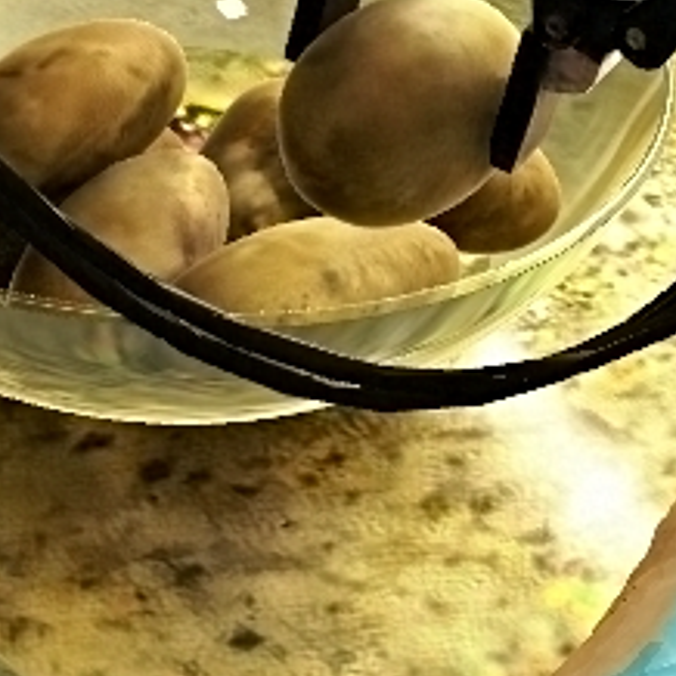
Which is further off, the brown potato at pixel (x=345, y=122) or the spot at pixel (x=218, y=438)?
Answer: the spot at pixel (x=218, y=438)
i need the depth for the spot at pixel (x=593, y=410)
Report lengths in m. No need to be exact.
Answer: 0.65 m
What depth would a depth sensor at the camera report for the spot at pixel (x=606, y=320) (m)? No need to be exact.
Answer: 0.69 m
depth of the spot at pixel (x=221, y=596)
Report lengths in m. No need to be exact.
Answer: 0.58 m
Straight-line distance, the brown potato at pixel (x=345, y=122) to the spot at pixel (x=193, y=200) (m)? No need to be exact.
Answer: 0.14 m
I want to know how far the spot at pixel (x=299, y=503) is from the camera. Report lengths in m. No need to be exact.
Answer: 0.61 m
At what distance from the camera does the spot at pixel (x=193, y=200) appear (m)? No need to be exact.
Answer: 0.60 m
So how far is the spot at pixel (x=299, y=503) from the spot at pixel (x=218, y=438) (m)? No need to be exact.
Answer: 0.04 m
